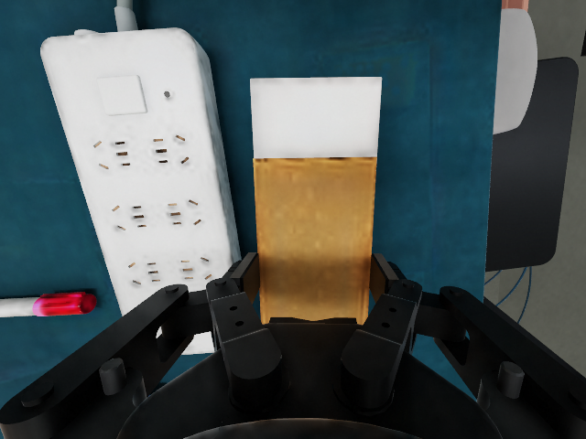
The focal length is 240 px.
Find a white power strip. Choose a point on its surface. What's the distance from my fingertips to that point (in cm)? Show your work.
Where the fingertips would meet: pixel (314, 268), depth ≈ 15.4 cm
White power strip: pixel (167, 159), depth ≈ 15.8 cm
Ahead = object depth - fingertip depth = 15.8 - 15.4 = 0.4 cm
Right of the fingertips ≈ -9.6 cm
Down from the fingertips ≈ -6.9 cm
Total distance = √(ahead² + right² + down²) = √(0.4² + (-9.6)² + (-6.9)²) = 11.8 cm
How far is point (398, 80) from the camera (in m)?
0.175
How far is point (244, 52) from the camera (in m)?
0.168
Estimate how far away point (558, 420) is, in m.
0.056
